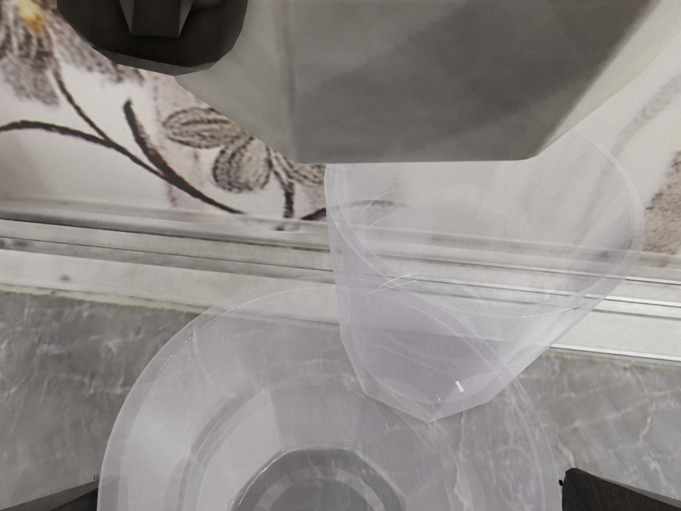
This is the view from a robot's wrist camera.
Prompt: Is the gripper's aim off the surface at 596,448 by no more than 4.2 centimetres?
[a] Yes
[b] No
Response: [b] No

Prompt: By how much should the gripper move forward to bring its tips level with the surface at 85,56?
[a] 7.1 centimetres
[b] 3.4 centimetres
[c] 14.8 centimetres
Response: [c] 14.8 centimetres

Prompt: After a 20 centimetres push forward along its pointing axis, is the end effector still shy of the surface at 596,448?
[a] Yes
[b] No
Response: [b] No

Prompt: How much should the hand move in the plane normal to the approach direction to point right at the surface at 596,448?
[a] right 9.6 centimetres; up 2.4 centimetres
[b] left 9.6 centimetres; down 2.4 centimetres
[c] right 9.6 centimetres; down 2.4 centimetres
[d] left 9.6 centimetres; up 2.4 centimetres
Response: [c] right 9.6 centimetres; down 2.4 centimetres

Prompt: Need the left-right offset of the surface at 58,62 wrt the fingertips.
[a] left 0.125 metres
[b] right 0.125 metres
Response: [a] left 0.125 metres

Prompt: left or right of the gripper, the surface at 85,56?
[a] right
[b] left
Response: [b] left

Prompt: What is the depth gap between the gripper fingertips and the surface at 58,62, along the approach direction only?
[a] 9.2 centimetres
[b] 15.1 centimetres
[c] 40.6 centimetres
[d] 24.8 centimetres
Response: [b] 15.1 centimetres

